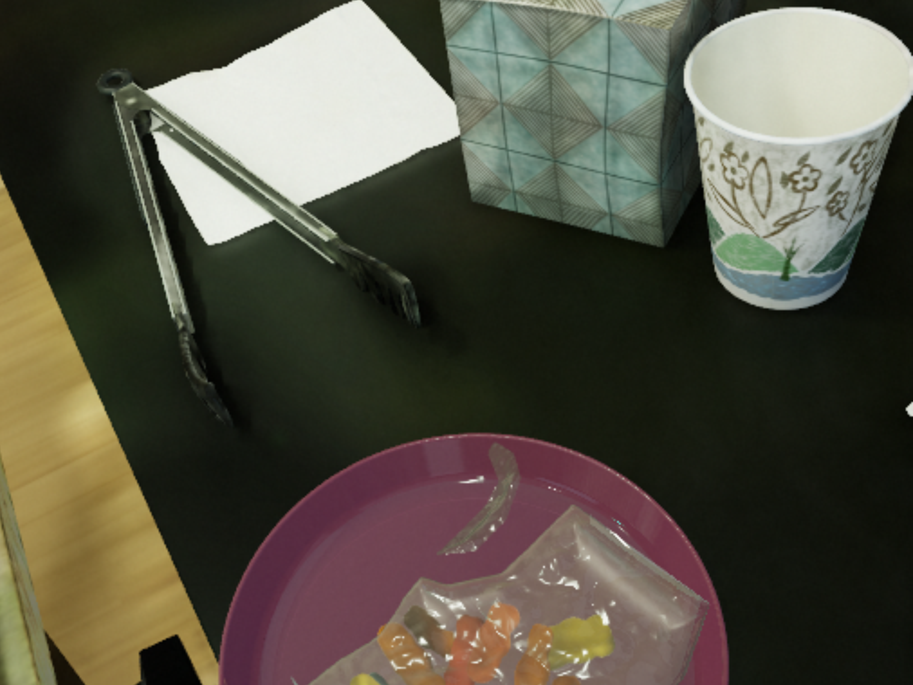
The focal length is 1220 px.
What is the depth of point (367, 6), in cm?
79.7
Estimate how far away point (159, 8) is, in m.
0.851
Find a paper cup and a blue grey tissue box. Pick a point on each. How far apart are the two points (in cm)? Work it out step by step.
Paper cup: at (767, 141), depth ≈ 47.4 cm
Blue grey tissue box: at (594, 6), depth ≈ 52.4 cm
Difference in the image plane ≈ 8.5 cm
Depth difference = 52.4 − 47.4 = 5.0 cm
Distance = √(difference in the image plane² + depth difference²) = √(8.5² + 5.0²) = 9.9 cm
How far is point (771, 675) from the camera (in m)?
0.443
